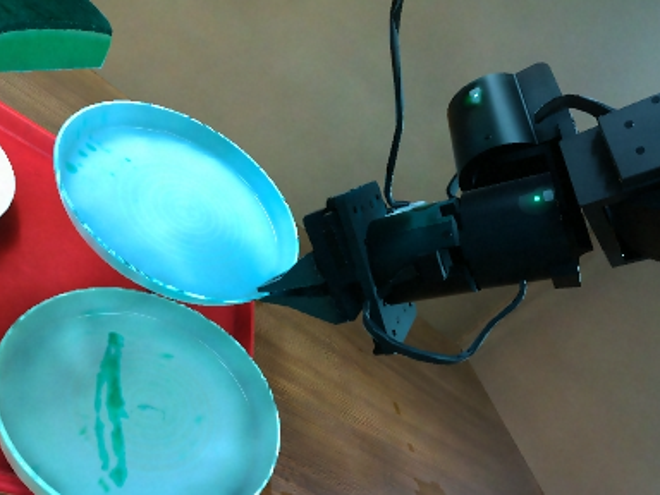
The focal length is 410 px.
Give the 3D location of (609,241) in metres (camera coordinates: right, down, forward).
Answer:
(0.138, -0.003, 0.195)

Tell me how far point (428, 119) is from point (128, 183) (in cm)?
52.4

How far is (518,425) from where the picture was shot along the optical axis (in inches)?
31.92

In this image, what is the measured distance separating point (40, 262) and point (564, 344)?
0.895 metres

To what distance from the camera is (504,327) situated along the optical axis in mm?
938

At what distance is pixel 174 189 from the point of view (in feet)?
1.051

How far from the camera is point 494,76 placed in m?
0.246

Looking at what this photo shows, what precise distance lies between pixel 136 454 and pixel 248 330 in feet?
0.553

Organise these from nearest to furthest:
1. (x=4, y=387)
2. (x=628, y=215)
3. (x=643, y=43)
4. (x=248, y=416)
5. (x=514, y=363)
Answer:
1. (x=628, y=215)
2. (x=4, y=387)
3. (x=248, y=416)
4. (x=643, y=43)
5. (x=514, y=363)

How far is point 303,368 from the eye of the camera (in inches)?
17.95

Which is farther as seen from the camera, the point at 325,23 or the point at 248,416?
the point at 325,23

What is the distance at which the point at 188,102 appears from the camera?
621 millimetres

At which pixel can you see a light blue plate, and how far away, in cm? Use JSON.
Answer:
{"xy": [128, 174], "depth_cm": 29.8}

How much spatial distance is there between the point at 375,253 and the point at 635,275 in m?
0.821

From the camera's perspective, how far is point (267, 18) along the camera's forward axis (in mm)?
574

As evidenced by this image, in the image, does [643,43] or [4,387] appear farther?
[643,43]

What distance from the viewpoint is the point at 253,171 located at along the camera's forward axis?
0.385 metres

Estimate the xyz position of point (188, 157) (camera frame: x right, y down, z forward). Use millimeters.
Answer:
(-121, -78, 355)
